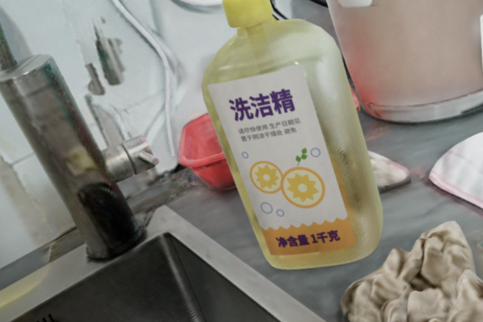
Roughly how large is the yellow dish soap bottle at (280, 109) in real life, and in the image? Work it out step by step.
Actual size ≈ 20.7 cm
Edges: (256, 22), (325, 266)
Size in pixels = √((325 − 256)² + (266 − 22)²) = 254 px
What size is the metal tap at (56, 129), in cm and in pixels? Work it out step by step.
Actual size ≈ 21.8 cm
Edges: (18, 60), (123, 253)
Size in pixels = √((123 − 18)² + (253 − 60)²) = 220 px
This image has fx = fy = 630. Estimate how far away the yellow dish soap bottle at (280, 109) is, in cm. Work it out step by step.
Depth = focal length × actual size / size in pixels = 630 × 20.7 / 254 = 51.3 cm
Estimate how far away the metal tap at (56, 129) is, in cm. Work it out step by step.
Depth = focal length × actual size / size in pixels = 630 × 21.8 / 220 = 62.4 cm
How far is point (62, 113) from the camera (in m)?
0.59
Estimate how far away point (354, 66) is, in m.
0.74
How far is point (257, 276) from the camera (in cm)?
54.7
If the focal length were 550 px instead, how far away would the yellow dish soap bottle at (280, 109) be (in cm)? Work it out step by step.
Depth = focal length × actual size / size in pixels = 550 × 20.7 / 254 = 44.8 cm
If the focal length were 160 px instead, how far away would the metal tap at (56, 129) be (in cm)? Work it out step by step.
Depth = focal length × actual size / size in pixels = 160 × 21.8 / 220 = 15.9 cm
